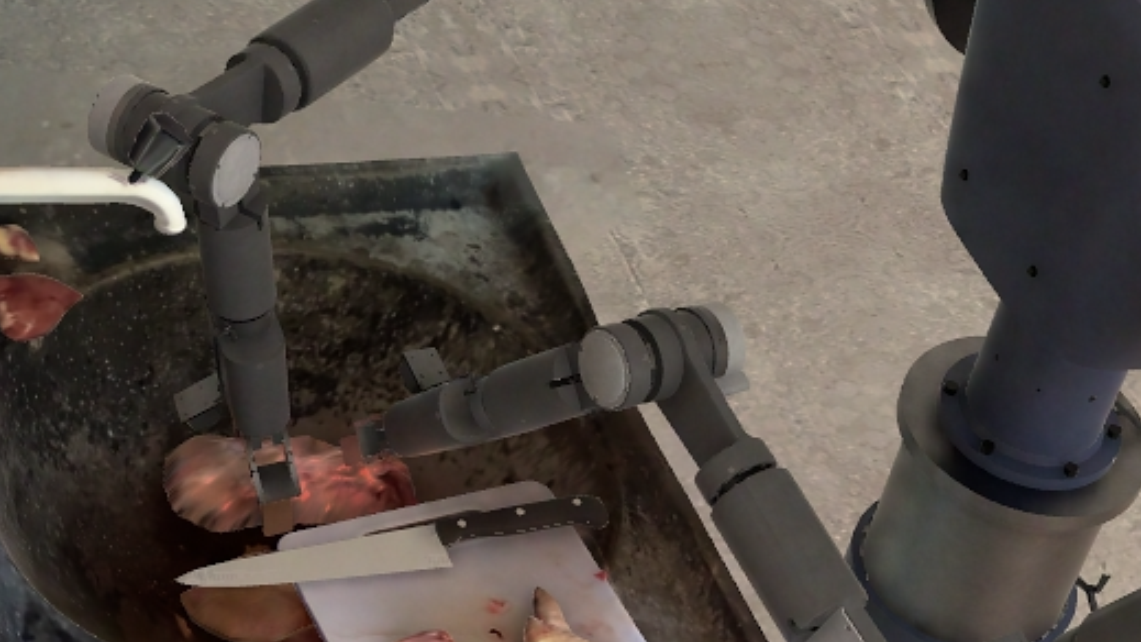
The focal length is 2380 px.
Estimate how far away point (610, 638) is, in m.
1.610
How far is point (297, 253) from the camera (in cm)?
183.2
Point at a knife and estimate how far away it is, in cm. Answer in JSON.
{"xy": [308, 563], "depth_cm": 159.3}
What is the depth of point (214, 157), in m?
1.528
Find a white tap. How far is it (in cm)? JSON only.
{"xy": [42, 183], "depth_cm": 141.5}
